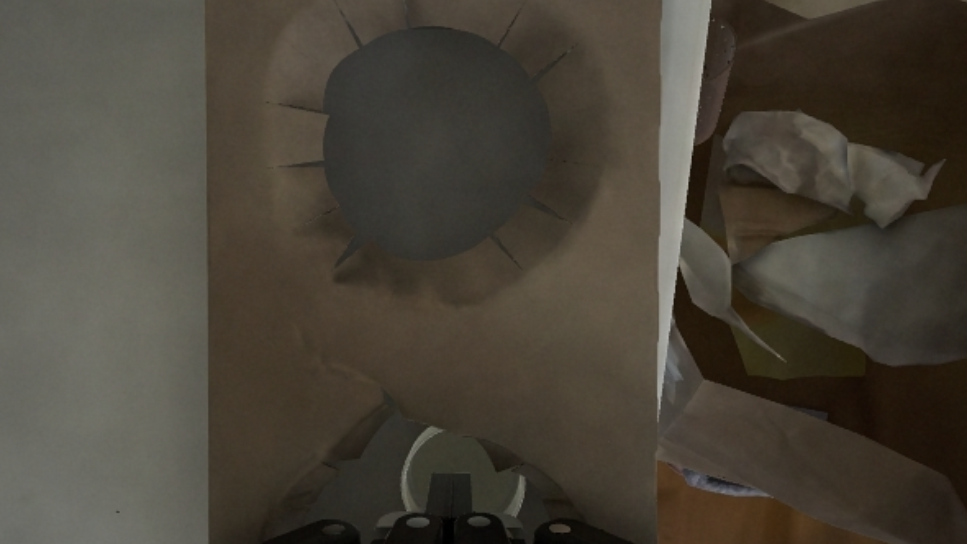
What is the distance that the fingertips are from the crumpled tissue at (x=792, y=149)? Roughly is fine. 0.36 m
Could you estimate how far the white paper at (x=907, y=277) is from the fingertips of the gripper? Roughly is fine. 0.36 m
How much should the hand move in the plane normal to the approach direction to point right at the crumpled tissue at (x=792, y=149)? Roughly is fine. right 0.23 m / up 0.15 m
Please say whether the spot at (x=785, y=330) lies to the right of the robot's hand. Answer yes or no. yes
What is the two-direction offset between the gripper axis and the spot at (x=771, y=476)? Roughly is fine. right 0.20 m / down 0.06 m
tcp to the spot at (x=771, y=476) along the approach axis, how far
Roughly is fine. 0.21 m
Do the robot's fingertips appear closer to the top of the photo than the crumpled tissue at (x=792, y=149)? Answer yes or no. no
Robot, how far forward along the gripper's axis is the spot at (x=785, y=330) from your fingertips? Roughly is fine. 0.32 m
